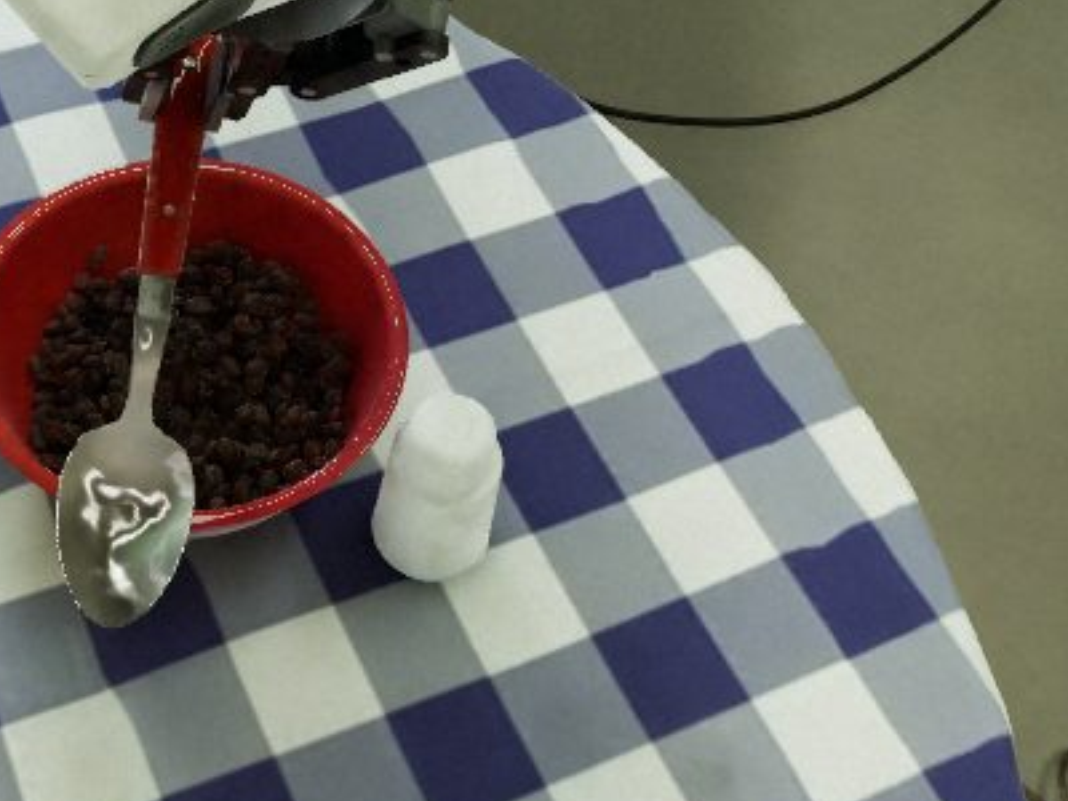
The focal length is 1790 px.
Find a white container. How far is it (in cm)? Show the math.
Pixel: (457, 484)
Edges: (384, 473), (496, 501)
Size in the image = √((496 - 384)² + (501 - 473)²) = 115 px
True size ≈ 4.0 cm
Depth = focal length · true size / size in the image = 1790 · 4.0 / 115 = 62.3 cm
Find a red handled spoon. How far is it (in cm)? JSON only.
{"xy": [134, 473], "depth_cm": 54.2}
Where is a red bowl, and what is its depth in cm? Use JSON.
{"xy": [244, 196], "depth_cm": 70.3}
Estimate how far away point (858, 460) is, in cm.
69.3
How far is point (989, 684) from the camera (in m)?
0.635
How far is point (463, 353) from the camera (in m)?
0.716
